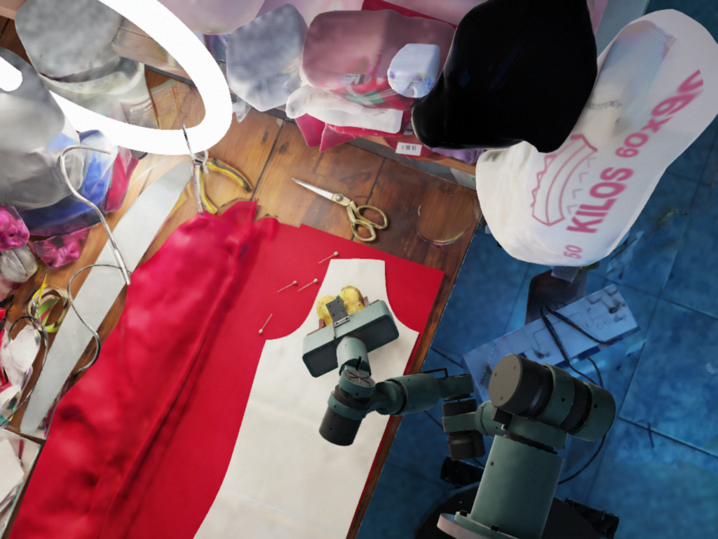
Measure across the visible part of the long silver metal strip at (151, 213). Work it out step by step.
Actual size: about 6.6 cm
Edges: (133, 202), (164, 221)
Size in pixels = sqrt((164 - 133)^2 + (221 - 202)^2) = 36 px
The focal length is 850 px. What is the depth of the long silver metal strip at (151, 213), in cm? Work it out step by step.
Depth = focal length * actual size / size in pixels = 850 * 6.6 / 36 = 155.8 cm
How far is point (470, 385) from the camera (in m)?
1.422
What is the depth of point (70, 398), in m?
1.517
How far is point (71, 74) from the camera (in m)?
1.524
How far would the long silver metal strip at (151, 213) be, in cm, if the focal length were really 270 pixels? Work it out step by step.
Depth = focal length * actual size / size in pixels = 270 * 6.6 / 36 = 49.5 cm
